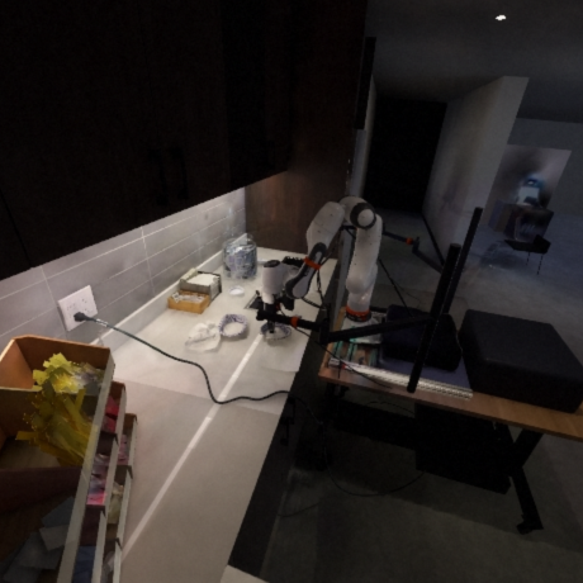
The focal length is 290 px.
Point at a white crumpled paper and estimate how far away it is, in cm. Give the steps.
Location: (202, 332)
Edges: (185, 342), (218, 331)
Size in pixels = sqrt((218 - 185)**2 + (342 - 331)**2) = 35 px
Real size ~ 14.8 cm
Depth = focal length * real size / size in pixels = 290 * 14.8 / 35 = 122.6 cm
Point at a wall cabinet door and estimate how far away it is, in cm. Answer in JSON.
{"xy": [246, 48], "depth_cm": 123.0}
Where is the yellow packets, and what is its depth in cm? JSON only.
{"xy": [53, 429], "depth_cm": 51.9}
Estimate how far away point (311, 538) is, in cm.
141.4
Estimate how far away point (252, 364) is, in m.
1.217
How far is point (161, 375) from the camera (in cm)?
112.4
